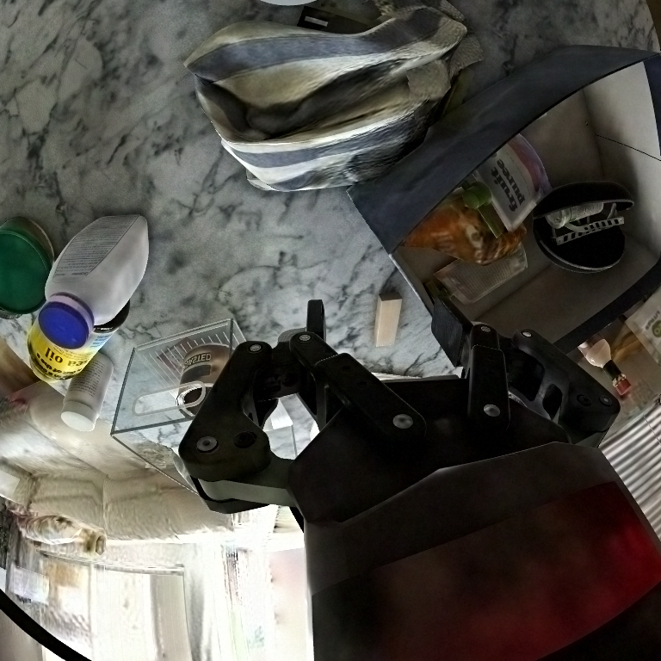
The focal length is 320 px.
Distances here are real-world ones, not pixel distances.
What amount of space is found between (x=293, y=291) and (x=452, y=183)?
8.37 inches

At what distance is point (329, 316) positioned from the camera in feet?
1.236

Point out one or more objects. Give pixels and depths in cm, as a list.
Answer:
- white bottle (101, 280): 17.5 cm
- sauce bottle (602, 357): 39.8 cm
- wooden block (382, 325): 38.3 cm

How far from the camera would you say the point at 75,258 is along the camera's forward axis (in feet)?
0.592

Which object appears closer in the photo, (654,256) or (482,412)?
(482,412)

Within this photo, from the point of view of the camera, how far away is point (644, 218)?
247 mm

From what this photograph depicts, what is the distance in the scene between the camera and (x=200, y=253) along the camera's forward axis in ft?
0.950

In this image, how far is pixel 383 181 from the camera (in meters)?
0.234

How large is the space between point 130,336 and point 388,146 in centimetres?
34.3

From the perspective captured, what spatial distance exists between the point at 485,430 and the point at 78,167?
1.105ft

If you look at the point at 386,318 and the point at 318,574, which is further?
the point at 386,318

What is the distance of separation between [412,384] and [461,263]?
10.99 inches

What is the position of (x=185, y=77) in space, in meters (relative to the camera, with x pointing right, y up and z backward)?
(-0.112, 0.195, -0.178)

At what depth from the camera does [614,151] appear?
231mm

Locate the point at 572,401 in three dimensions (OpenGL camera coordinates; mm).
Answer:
(78, -23, -81)

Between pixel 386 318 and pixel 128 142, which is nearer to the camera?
pixel 128 142

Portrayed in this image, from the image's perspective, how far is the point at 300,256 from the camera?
315mm

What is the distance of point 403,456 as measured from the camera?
0.073 metres
